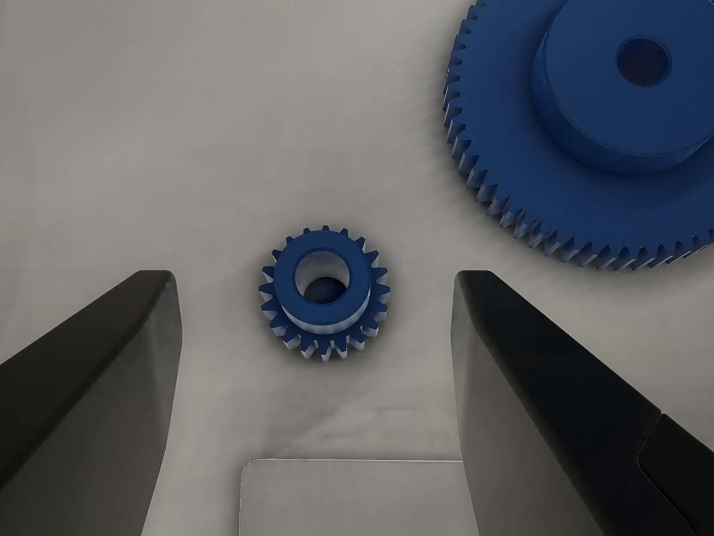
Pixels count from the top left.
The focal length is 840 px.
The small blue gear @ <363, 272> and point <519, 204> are 3.2 centimeters apart.
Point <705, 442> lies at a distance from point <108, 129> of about 12.2 centimeters.
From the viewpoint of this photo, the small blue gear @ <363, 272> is 13.2 centimeters away.
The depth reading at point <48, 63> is 16.1 centimeters.
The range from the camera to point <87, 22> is 16.3 centimeters.
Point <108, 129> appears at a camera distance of 15.9 centimeters.
